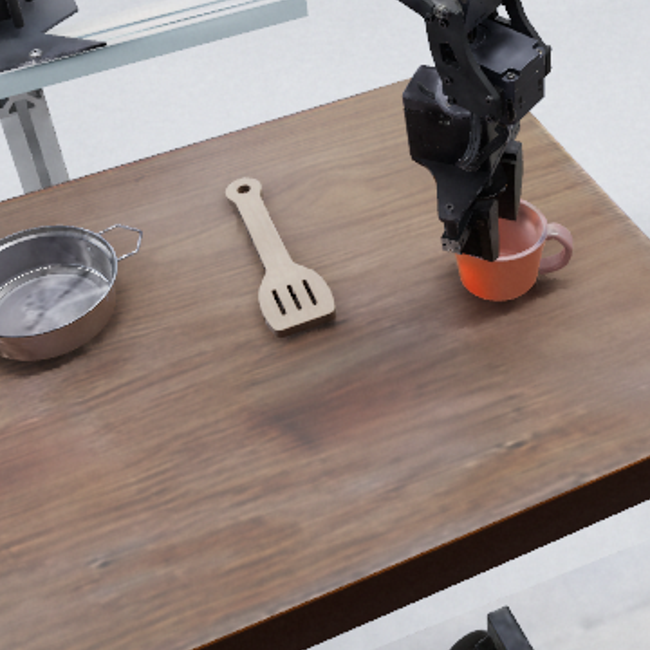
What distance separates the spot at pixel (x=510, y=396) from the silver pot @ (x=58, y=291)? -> 29.7 centimeters
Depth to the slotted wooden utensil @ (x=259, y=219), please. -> 79.6 centimeters
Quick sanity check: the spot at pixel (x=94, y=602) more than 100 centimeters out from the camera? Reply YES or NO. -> NO
